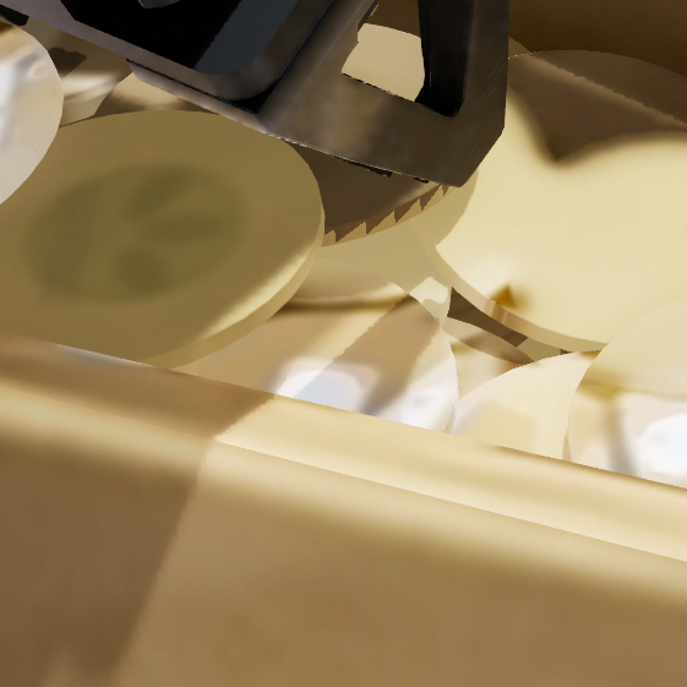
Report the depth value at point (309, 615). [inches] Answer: 22.3
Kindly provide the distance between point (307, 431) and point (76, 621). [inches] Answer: 1.4
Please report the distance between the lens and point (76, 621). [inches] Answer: 22.5
